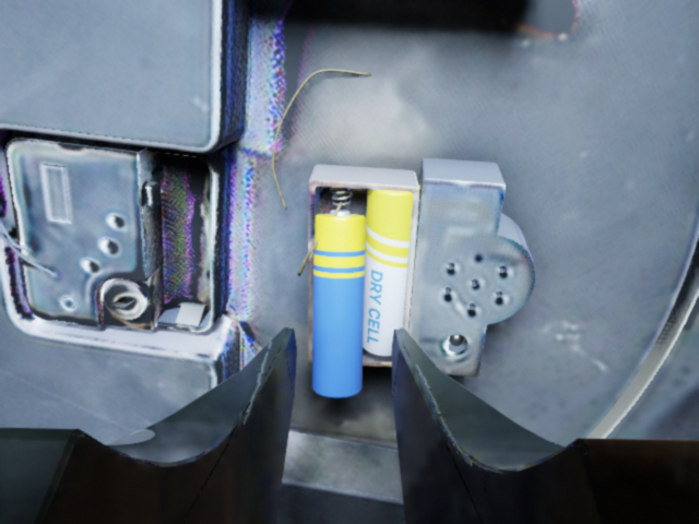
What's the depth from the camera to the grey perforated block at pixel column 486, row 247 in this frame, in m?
~0.142 m.
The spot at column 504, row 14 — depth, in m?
~0.133 m.
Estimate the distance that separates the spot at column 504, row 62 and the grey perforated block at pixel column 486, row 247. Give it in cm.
~4.6 cm.
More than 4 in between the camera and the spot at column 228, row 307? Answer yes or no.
Yes.
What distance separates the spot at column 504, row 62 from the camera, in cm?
~13.8 cm.
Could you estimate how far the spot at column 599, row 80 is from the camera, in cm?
~13.7 cm.
